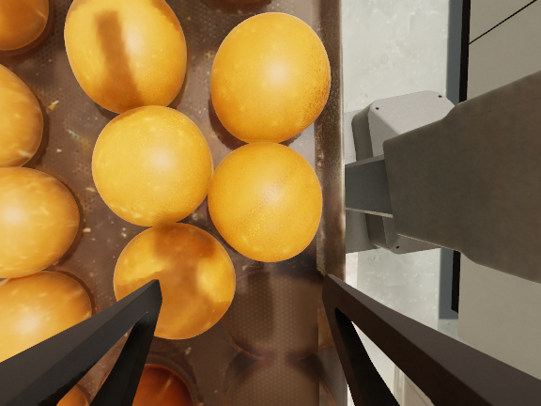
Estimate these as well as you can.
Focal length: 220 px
The depth of the unscored orange bun at (253, 191) is 152 mm.
A string stretched from the unscored orange bun at (253, 191) to the point at (450, 222) would measure 280 mm.
In this photo, of the point at (450, 222) and the point at (265, 276), the more distant one is the point at (450, 222).
The Euclidean distance from the point at (183, 10) to the baked bun at (145, 167) measures 169 mm.
Between the point at (133, 340) and the baked bun at (145, 167), the one closer to the camera is the point at (133, 340).
